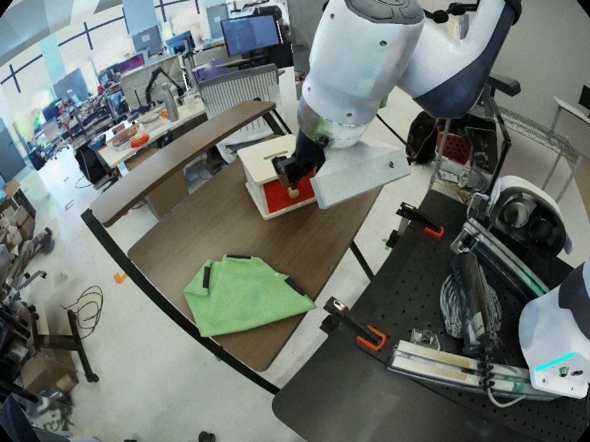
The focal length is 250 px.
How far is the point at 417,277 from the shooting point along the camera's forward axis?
1.277 feet

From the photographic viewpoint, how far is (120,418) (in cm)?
70.2

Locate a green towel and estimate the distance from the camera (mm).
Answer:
[233,303], 402 mm

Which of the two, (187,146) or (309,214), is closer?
(309,214)

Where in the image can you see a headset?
(537,221)

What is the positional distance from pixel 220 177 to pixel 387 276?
1.712ft

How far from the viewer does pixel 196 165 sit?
2.10 metres

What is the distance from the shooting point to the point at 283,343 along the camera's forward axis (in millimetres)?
356

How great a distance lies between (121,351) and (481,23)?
164.2 cm

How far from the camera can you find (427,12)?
0.585 feet

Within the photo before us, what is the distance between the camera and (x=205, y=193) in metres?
0.64

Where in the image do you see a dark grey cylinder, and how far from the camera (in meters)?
(472,328), 0.268 meters

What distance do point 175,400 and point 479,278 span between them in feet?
3.96

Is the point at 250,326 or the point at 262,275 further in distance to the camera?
the point at 262,275

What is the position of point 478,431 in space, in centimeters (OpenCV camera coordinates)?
(26.9, 30.8, 19.1)

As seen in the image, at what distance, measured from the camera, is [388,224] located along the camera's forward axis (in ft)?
4.73

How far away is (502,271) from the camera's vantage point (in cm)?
34.6

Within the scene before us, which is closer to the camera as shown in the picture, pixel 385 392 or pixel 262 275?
pixel 385 392

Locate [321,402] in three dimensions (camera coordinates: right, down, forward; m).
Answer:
(0.037, 0.252, 0.277)

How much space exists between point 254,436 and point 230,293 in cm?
79.6
